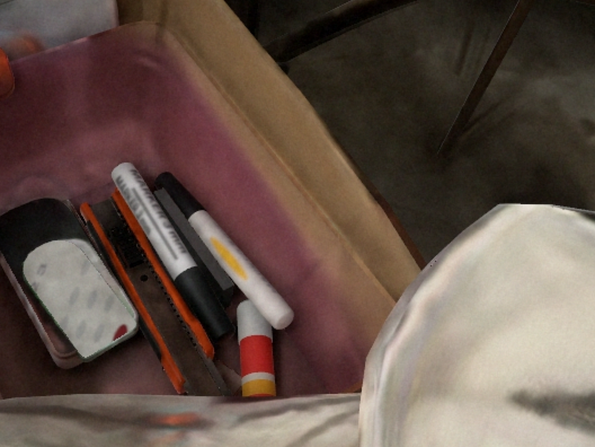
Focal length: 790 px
1. Hey, which is nearer the camera, the spot at [383, 35] or the white black rounded case at [76, 309]?
the white black rounded case at [76, 309]
2. Given the spot at [553, 318] and the orange utility knife at [138, 255], return the one closer to the camera.
the spot at [553, 318]
3. Tell me if the spot at [411, 171] is nearer to the camera than 60 inches.
yes
4. Check which of the spot at [389, 291] and the spot at [280, 339] is farther from the camera.
the spot at [280, 339]
5. Tell me if the spot at [525, 400] is nearer to the camera than 5 inches.
no
6. distance from camera to the spot at [198, 252]? A rough figure will do.
18 inches
7. How much distance lies between the orange utility knife at [138, 255] and the spot at [525, 400], point to point? A rough figure will do.
12 inches
